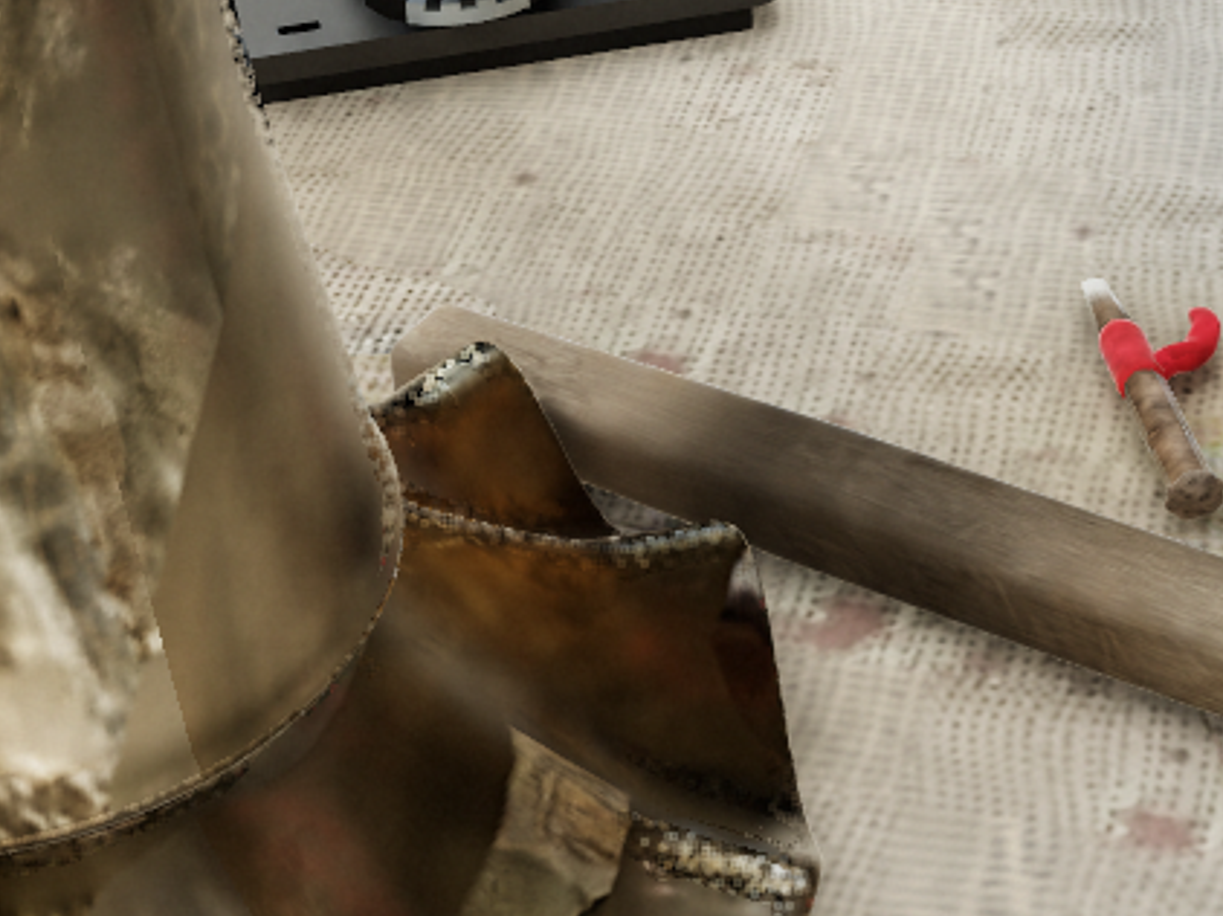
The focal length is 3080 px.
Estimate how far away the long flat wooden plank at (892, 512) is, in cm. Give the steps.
True size ≈ 3.7 cm
Endpoints: (866, 590), (915, 449)
Size in pixels = sqrt((915 - 866)^2 + (590 - 449)^2) = 149 px
Depth = focal length * true size / size in pixels = 3080 * 3.7 / 149 = 76.5 cm
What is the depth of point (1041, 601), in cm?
72.3
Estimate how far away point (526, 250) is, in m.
0.903
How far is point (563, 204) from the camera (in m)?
0.921
